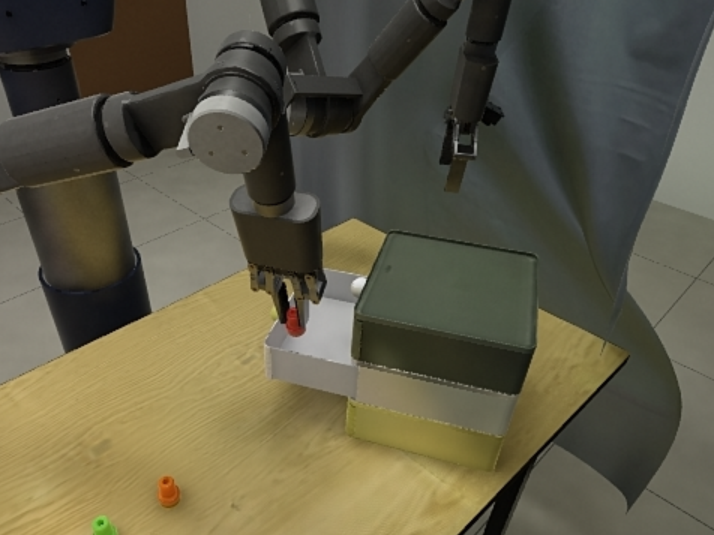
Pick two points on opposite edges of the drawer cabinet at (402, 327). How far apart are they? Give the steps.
Real size: about 29.0 cm
Edges: (373, 443), (427, 235)
Size in the image = sqrt((427 - 373)^2 + (443 - 235)^2) = 215 px
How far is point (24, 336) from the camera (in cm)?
204.8
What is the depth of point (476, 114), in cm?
79.0
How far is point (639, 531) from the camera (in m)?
1.482
